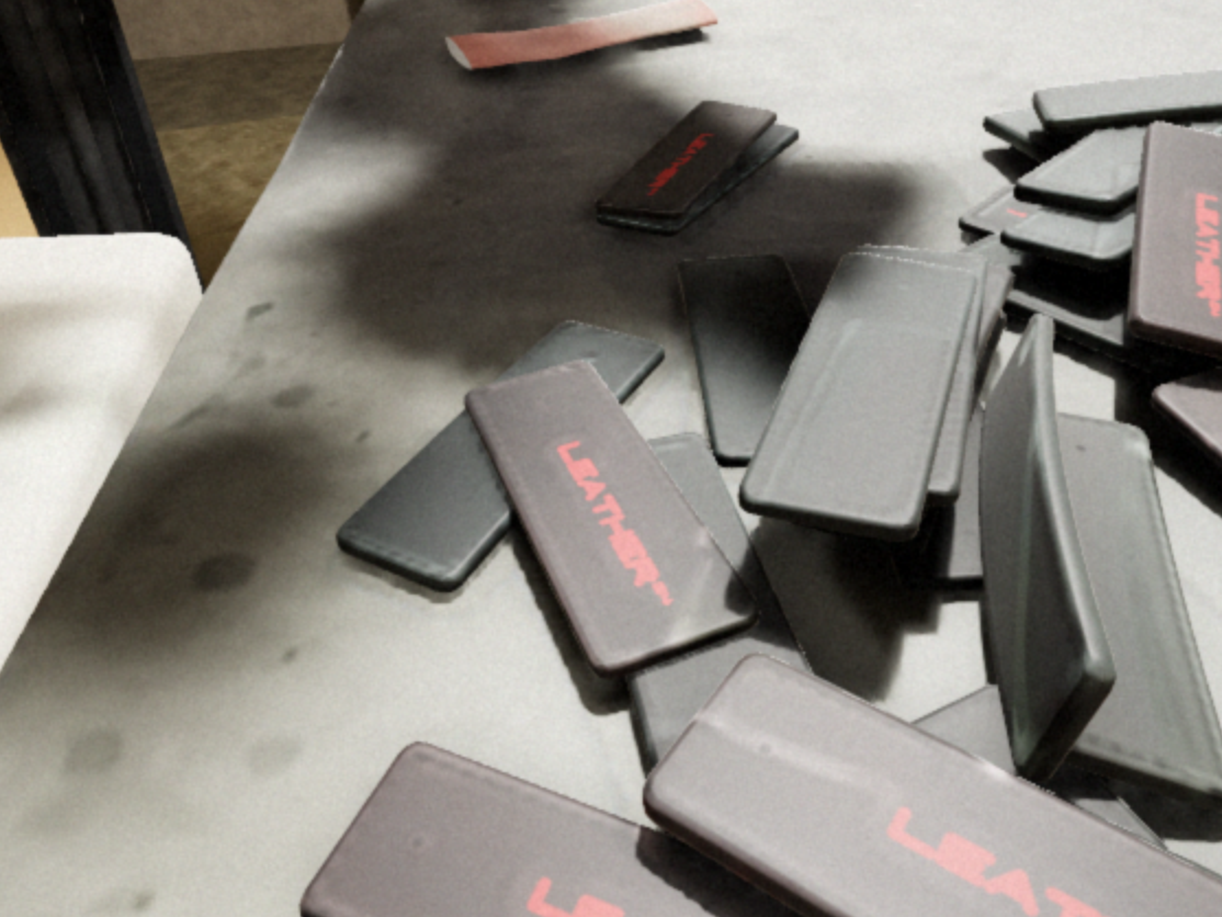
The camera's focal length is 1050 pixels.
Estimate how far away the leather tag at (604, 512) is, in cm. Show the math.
Physical size ≈ 2.3 cm
Opposite edges: (533, 547), (673, 480)
Size in pixels = √((673 − 533)² + (547 − 480)²) = 155 px
Distance from the camera = focal length × physical size ÷ size in pixels = 1050 × 2.3 ÷ 155 = 15.6 cm
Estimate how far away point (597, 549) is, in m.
0.142
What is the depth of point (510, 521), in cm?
15.3
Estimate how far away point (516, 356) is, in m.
0.194
